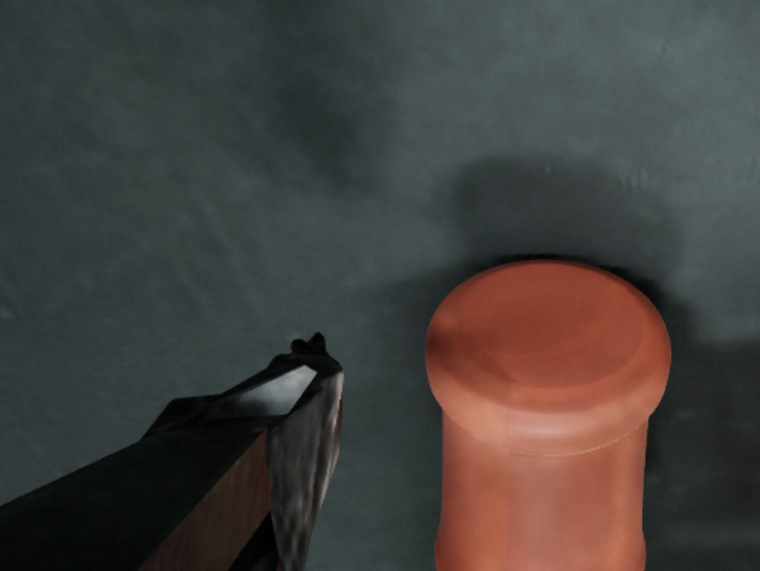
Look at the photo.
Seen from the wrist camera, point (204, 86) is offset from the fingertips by 47 millimeters left.
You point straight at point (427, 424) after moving 20 millimeters left and 30 millimeters down.
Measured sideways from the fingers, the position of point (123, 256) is 64 millimeters left.
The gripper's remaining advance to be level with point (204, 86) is 24 millimeters.
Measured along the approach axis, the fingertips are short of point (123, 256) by 32 millimeters.
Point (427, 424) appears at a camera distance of 185 millimeters.
